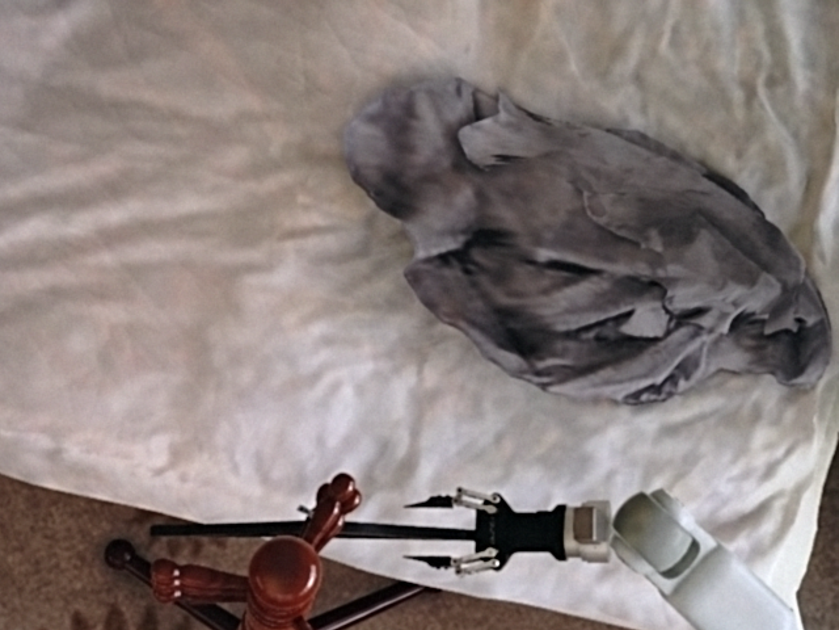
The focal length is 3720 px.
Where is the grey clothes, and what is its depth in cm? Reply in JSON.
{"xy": [536, 232], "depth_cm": 506.9}
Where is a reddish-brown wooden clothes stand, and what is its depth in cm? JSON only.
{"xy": [275, 593], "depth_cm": 393.9}
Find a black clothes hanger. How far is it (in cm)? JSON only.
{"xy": [210, 530], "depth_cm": 453.5}
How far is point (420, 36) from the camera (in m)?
5.199
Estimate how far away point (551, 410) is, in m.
5.155
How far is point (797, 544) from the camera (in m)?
5.272
